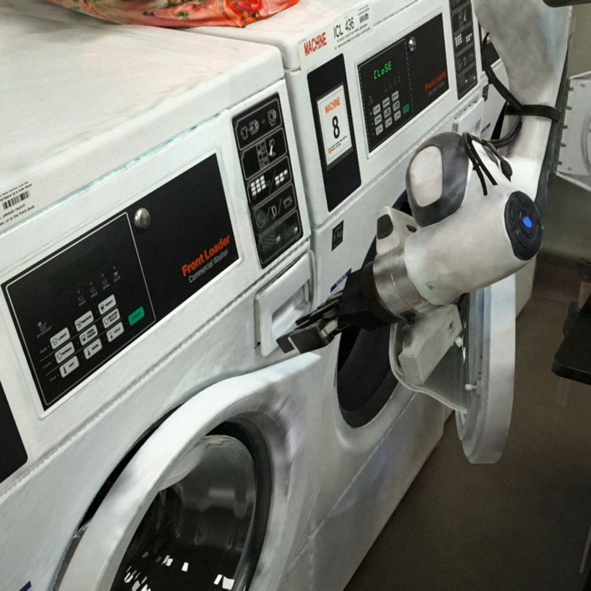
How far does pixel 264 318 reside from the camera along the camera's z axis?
1188 millimetres

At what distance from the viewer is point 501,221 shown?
37.23 inches

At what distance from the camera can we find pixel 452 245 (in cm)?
97.7

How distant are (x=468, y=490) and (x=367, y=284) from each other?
1213 mm

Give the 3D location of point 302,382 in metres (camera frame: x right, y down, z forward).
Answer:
(0.009, 0.117, 1.283)

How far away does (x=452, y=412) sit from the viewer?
2.386 meters

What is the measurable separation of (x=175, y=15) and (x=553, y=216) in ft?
5.728

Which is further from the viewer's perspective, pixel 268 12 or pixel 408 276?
pixel 268 12

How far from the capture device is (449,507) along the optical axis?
82.50 inches

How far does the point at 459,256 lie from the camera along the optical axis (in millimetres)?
973

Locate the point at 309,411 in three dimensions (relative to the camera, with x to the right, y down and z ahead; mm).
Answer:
(19, 162, 1329)

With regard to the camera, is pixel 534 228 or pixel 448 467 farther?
pixel 448 467

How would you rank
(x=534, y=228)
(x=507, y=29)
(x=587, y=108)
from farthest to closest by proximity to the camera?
(x=587, y=108) > (x=507, y=29) > (x=534, y=228)

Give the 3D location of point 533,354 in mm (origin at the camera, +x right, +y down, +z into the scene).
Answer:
(655, 163, 2610)

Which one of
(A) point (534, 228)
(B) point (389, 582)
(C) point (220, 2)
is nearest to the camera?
(A) point (534, 228)

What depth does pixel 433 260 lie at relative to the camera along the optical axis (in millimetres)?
996

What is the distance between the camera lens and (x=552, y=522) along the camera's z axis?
205.7 cm

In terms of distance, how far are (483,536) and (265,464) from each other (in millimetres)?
879

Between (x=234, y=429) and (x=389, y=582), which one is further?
(x=389, y=582)

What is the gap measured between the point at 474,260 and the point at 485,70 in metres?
0.232

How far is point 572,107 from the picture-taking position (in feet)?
7.973

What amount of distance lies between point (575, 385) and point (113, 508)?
1772mm

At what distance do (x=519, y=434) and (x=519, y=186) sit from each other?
1.376 metres
